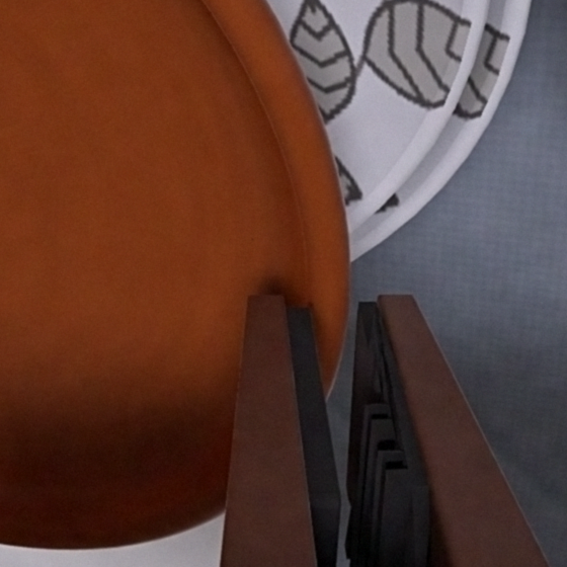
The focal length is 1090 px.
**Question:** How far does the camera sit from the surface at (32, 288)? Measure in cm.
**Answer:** About 16 cm

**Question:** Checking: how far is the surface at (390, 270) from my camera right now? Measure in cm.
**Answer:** About 23 cm

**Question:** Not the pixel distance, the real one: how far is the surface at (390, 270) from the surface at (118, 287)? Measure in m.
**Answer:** About 0.08 m

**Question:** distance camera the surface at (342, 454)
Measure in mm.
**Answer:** About 266 mm

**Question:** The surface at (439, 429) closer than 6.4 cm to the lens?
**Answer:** No

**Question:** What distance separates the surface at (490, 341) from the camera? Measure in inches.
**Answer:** About 9 in

